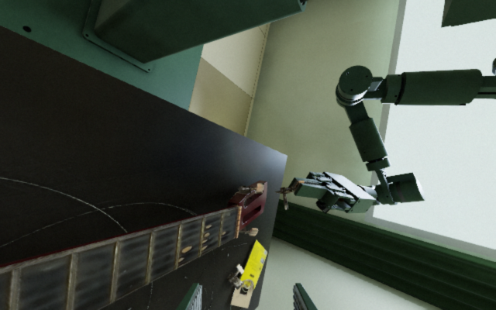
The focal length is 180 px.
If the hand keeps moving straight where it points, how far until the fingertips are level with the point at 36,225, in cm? 0.5 cm.
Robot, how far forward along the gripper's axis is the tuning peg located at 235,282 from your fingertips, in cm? 28.8 cm.
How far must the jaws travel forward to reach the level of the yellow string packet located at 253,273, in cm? 38.0 cm.
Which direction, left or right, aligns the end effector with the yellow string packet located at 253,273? Right.
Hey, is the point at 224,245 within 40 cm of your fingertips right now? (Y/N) Y.
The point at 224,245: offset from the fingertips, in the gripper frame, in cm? Left by 5.3 cm, then down by 4.5 cm, then forward by 26.0 cm.
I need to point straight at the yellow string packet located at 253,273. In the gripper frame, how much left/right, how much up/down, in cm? Right by 1.7 cm, then down by 16.0 cm.
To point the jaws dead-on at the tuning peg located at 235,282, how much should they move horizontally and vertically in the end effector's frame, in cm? Left by 2.9 cm, then down by 13.6 cm.
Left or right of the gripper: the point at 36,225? Left.
